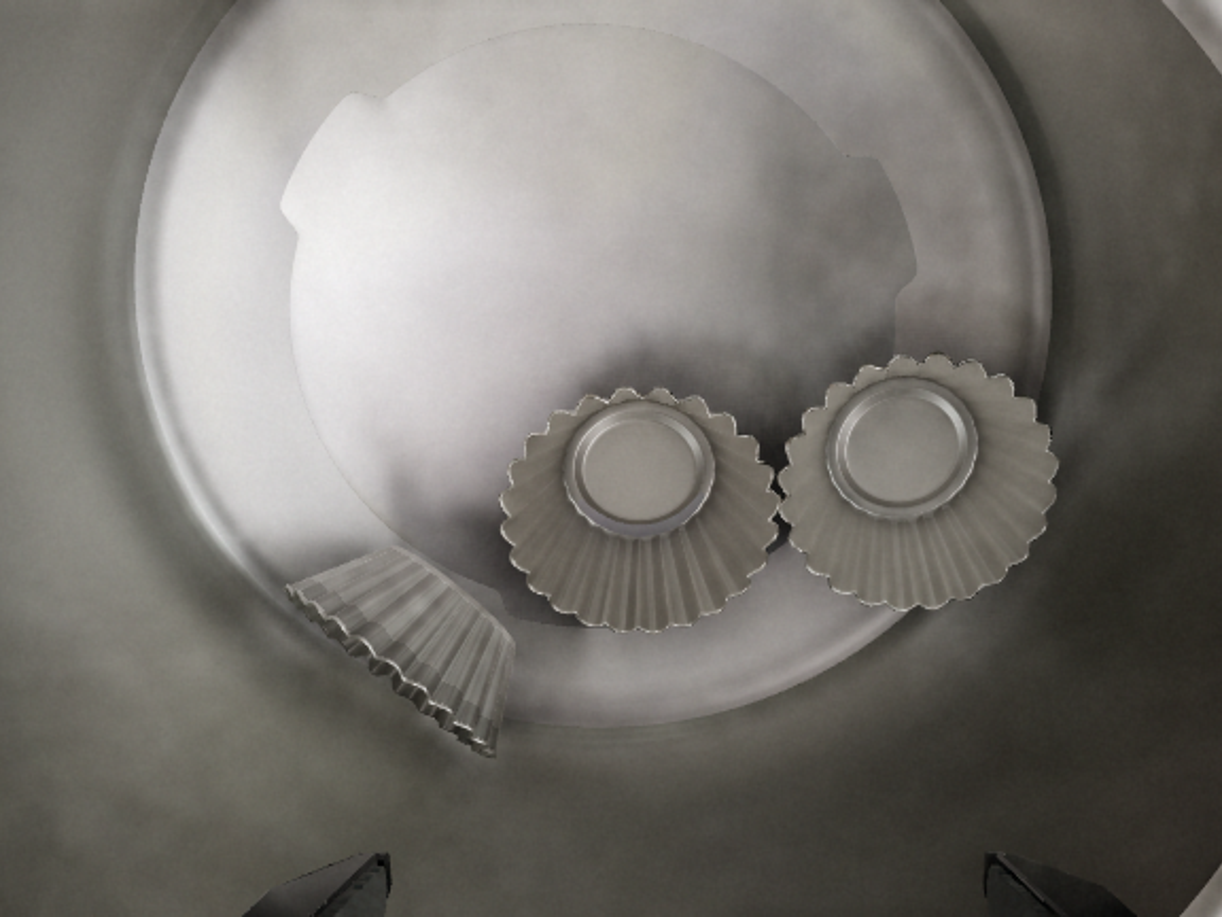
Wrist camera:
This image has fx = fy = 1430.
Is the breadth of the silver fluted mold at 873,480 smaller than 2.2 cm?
No.
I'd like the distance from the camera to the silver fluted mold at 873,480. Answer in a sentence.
The silver fluted mold at 873,480 has a depth from the camera of 29.3 cm.
